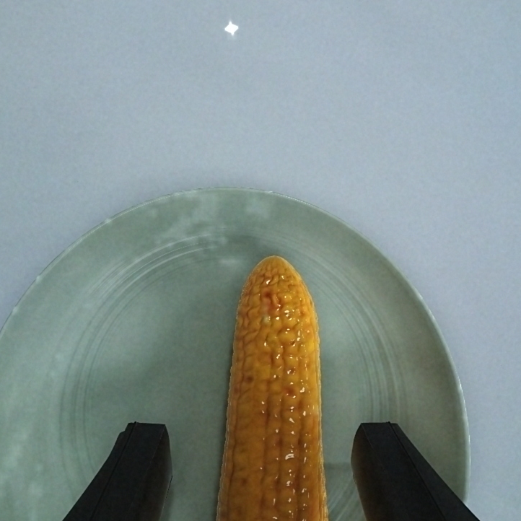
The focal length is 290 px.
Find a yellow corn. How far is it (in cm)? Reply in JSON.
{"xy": [287, 355], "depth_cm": 10.6}
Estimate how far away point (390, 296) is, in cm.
13.9
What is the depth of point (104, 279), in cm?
14.9
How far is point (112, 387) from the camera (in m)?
0.137
